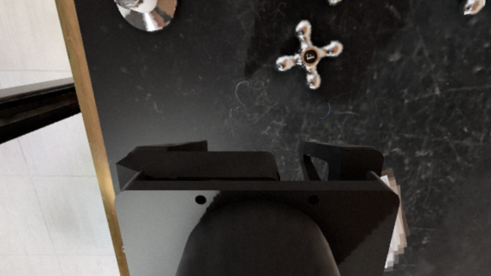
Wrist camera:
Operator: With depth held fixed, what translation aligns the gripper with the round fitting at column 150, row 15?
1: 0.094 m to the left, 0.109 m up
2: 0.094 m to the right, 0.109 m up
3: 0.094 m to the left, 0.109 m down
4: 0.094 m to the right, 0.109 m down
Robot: 1
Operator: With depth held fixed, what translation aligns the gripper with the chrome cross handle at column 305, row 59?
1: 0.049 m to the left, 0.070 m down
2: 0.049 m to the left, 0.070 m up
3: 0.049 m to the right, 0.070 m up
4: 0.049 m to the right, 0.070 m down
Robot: 3
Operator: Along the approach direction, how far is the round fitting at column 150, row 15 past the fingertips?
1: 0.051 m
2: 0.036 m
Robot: 1
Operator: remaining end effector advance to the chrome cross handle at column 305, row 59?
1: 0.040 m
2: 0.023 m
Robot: 1
